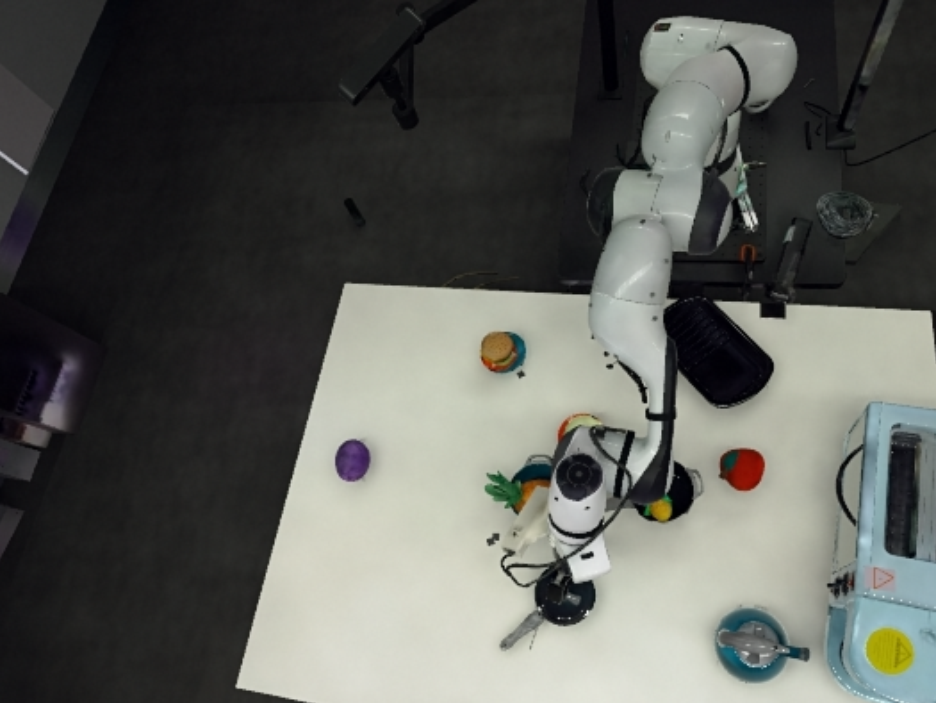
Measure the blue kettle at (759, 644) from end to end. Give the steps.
Actual size ≈ 12.3 cm
Endpoints: (731, 676), (780, 622)
Size in pixels = √((780 − 731)² + (676 − 622)²) = 73 px
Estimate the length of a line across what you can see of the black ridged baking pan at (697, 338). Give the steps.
Actual size ≈ 15.3 cm
Endpoints: (684, 377), (737, 324)
Size in pixels = √((737 − 684)² + (377 − 324)²) = 75 px
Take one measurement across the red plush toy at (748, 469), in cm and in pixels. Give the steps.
Actual size ≈ 7.6 cm
Endpoints: (720, 469), (764, 469)
Size in pixels = 764 − 720 = 44 px
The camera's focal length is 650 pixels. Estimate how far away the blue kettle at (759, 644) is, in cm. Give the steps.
Depth = focal length × actual size ÷ size in pixels = 650 × 12.3 ÷ 73 = 109.5 cm
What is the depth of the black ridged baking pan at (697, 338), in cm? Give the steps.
Depth = focal length × actual size ÷ size in pixels = 650 × 15.3 ÷ 75 = 132.6 cm
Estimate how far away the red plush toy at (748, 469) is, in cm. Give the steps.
Depth = focal length × actual size ÷ size in pixels = 650 × 7.6 ÷ 44 = 112.3 cm
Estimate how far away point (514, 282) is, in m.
2.366
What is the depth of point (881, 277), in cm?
212.9
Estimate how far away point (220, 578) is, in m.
2.193
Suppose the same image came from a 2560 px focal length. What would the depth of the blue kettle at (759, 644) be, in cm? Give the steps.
Depth = focal length × actual size ÷ size in pixels = 2560 × 12.3 ÷ 73 = 431.3 cm
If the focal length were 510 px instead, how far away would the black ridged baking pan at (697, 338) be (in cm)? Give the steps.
Depth = focal length × actual size ÷ size in pixels = 510 × 15.3 ÷ 75 = 104.0 cm
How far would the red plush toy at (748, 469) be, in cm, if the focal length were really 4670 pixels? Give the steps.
Depth = focal length × actual size ÷ size in pixels = 4670 × 7.6 ÷ 44 = 806.6 cm
